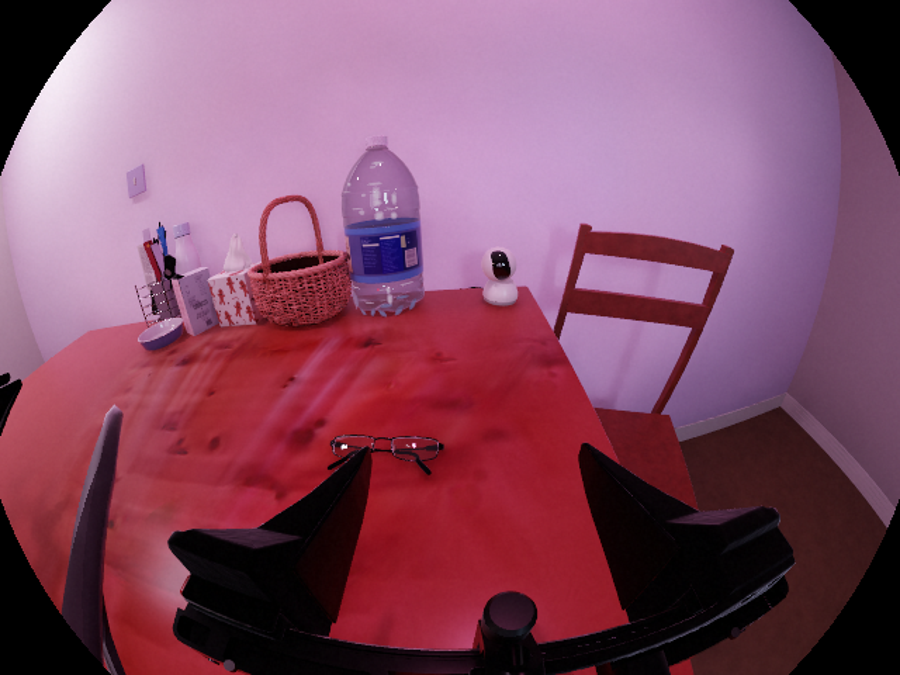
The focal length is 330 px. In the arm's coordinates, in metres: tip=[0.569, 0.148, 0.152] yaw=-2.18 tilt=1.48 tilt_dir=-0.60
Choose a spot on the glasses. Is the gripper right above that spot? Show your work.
Glasses: at (411, 452)
Where the gripper would land: (472, 587)
Error right in the picture: about -0.057 m
Error up in the picture: about 0.142 m
Picture right, in the arm's axes = (cos(yaw), sin(yaw)) = (cos(-2.18), sin(-2.18)) = (-0.572, -0.820)
Picture up, in the arm's axes = (-sin(yaw), cos(yaw)) = (0.820, -0.572)
Move = error right * picture right + error up * picture up = -0.057 * (-0.572, -0.820) + 0.142 * (0.820, -0.572) = (0.149, -0.034) m
New position = tip + move = (0.569, 0.148) + (0.149, -0.034) = (0.718, 0.114) m
Distance to move = sqrt(0.149^2 + (-0.034)^2) = 0.153 m
Lined up (within 0.02 m)? 0.153 >= 0.02, so no
